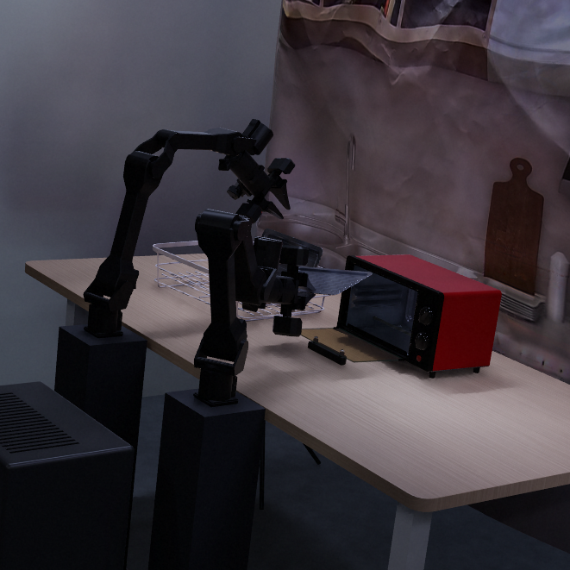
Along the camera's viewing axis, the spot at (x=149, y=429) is 4.43 meters out.
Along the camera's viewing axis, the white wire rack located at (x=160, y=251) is 3.26 meters out.
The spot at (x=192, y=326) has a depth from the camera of 3.02 meters.
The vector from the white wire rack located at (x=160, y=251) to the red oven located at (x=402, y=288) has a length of 0.60 meters.
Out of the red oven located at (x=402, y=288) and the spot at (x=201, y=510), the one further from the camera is the red oven located at (x=402, y=288).
